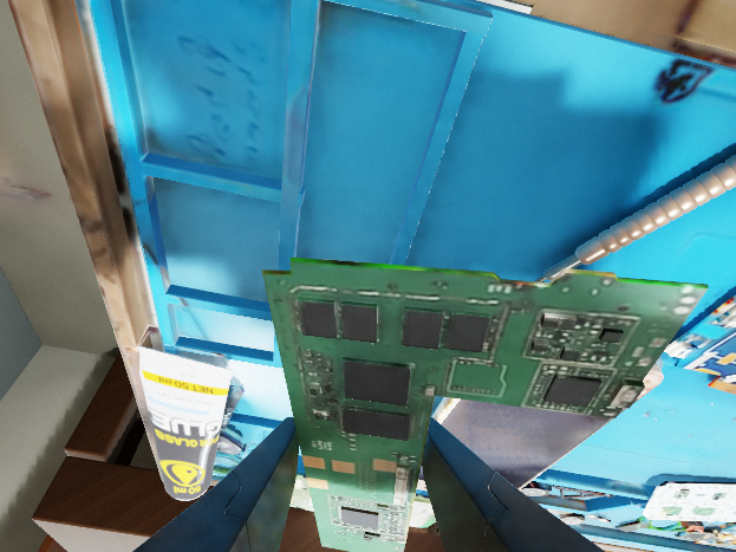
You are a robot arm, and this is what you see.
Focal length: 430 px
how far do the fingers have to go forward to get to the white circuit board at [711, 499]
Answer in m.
0.07 metres
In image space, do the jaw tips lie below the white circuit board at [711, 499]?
no
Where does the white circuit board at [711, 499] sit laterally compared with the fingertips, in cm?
right by 22 centimetres
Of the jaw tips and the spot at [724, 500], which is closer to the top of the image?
the jaw tips
